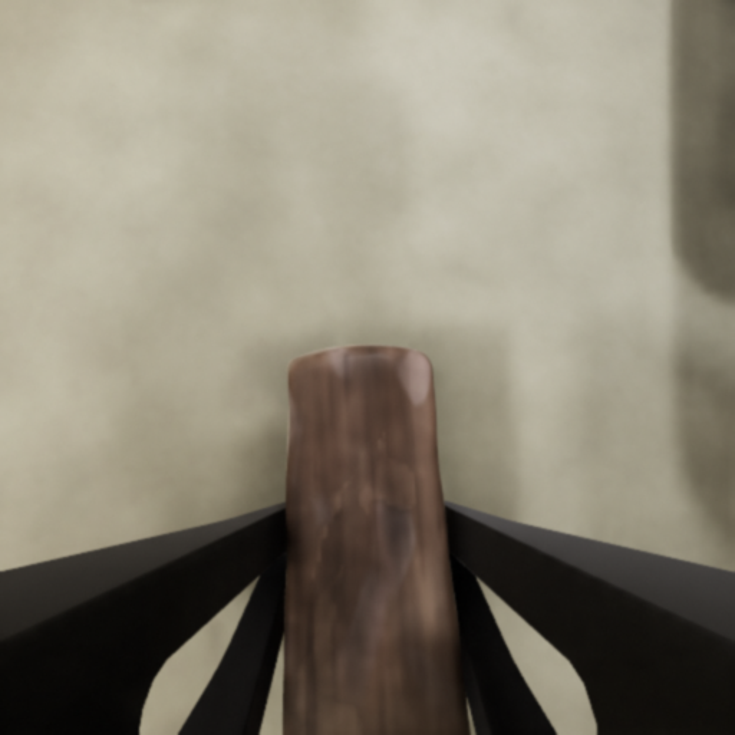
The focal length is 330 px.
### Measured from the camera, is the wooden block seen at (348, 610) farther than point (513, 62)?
no

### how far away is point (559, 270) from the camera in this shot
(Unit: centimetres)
Approximately 11.4 cm.

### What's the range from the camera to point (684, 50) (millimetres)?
128 mm from the camera.

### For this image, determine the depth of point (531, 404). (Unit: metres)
Depth: 0.108 m.

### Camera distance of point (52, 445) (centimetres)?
It's about 9.8 cm away.

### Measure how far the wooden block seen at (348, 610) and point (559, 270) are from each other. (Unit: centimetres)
Estimated: 11.7 cm.

